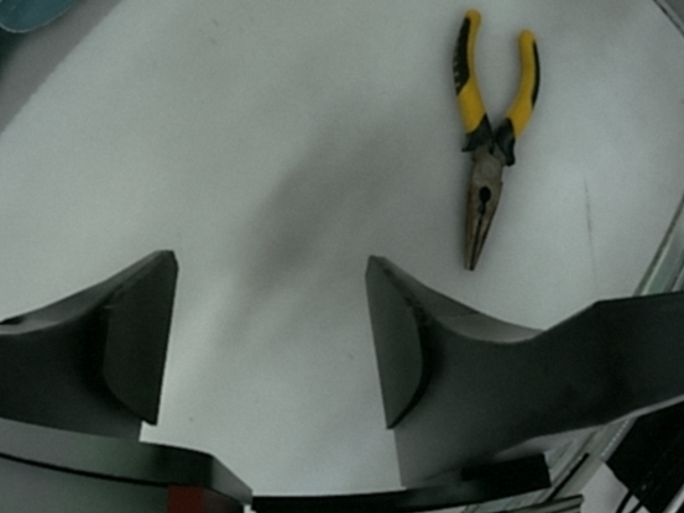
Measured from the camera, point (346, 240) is 10 inches away.
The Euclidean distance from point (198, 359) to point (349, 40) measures 8 inches.
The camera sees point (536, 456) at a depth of 3 inches.
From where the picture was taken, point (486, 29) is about 10 inches away.
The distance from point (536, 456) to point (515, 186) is 8 inches.
